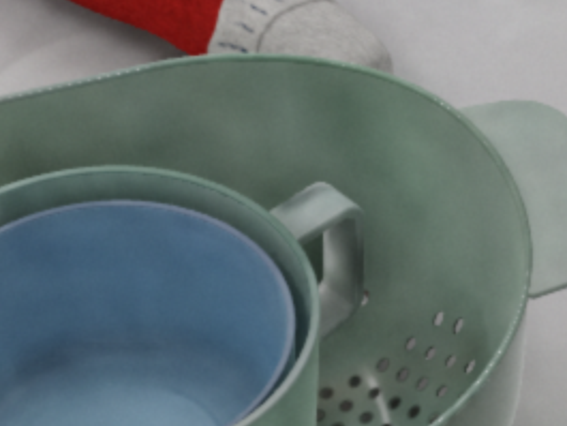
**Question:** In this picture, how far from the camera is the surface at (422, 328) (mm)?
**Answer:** 1205

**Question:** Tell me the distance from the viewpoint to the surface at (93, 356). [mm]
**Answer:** 1198

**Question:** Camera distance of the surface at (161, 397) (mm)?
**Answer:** 1183

